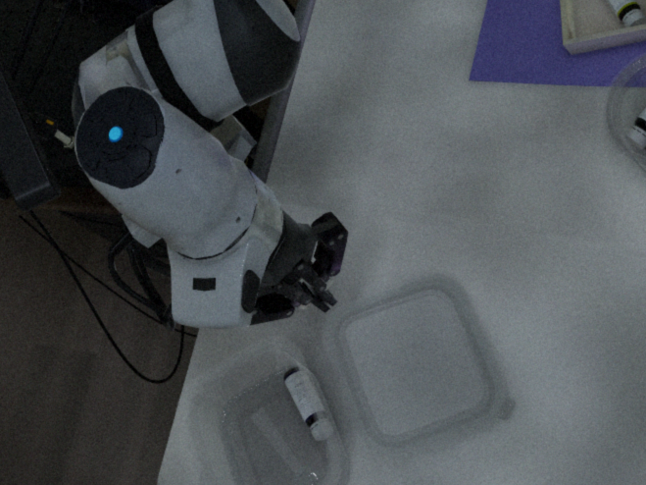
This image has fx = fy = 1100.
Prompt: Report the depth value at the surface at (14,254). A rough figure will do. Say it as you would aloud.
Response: Two hundred thirty-nine centimetres.

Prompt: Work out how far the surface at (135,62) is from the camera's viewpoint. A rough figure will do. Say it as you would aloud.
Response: Eighty-one centimetres.

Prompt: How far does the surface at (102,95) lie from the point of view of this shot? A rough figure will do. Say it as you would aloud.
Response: Seventy-seven centimetres.

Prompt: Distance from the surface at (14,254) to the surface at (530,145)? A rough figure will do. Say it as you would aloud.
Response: One hundred fifty-three centimetres.

